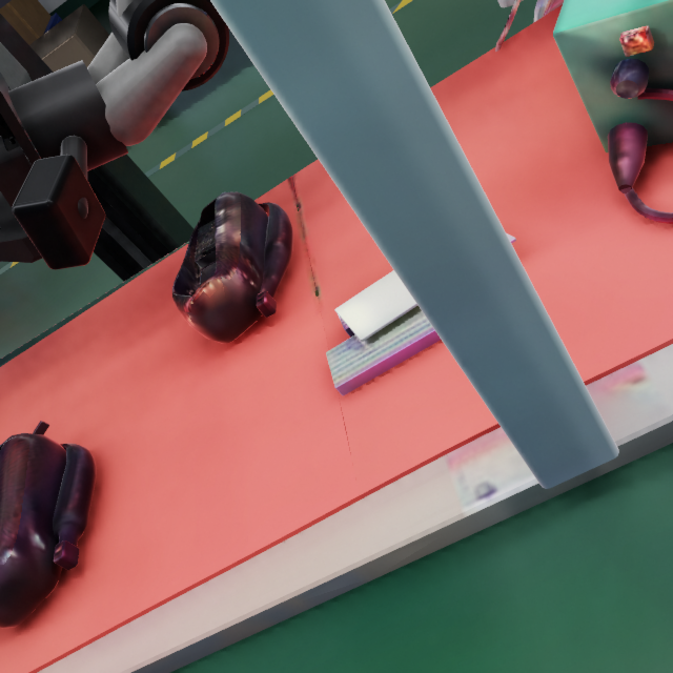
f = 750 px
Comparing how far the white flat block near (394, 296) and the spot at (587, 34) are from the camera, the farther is the white flat block near (394, 296).
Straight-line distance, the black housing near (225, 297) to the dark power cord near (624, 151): 9.0in.
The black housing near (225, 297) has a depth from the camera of 17.3in.
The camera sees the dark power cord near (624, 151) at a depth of 14.1in.
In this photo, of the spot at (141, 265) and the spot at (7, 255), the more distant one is the spot at (141, 265).
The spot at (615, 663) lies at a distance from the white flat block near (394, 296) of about 7.8in.
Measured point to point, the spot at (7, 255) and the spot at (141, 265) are 24.7in apart.
